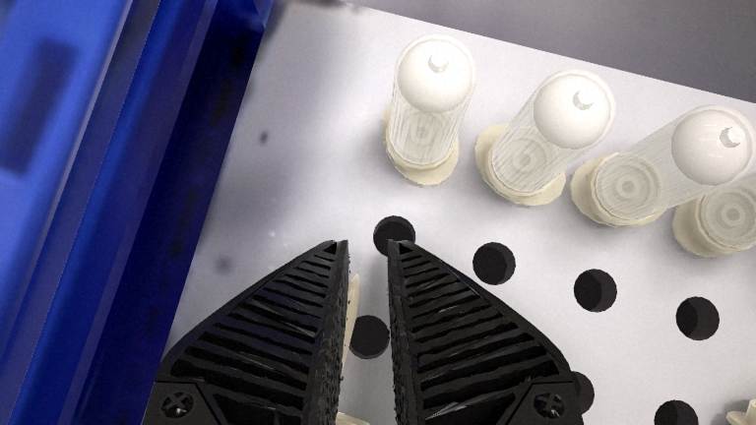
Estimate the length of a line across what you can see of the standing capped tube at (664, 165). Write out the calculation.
True size ≈ 1.4 cm
Opposite edges: (649, 134), (683, 202)
Size in pixels = √((683 − 649)² + (202 − 134)²) = 76 px
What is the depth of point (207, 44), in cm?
20.6
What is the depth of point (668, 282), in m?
0.16
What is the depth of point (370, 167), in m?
0.17
